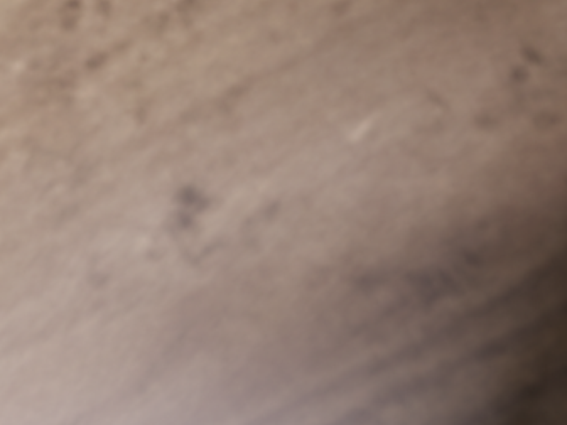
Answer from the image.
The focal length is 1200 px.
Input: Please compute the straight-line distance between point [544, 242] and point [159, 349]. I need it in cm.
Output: 6.0
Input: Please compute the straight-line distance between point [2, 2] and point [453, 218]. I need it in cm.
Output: 8.0
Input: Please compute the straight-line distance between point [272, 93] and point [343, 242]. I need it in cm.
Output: 2.5
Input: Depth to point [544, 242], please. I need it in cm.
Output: 17.4
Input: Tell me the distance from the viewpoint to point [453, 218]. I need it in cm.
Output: 17.7
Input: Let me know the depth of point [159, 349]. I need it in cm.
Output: 18.1
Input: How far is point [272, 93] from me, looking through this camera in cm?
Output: 18.4
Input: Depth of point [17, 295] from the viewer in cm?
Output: 18.6
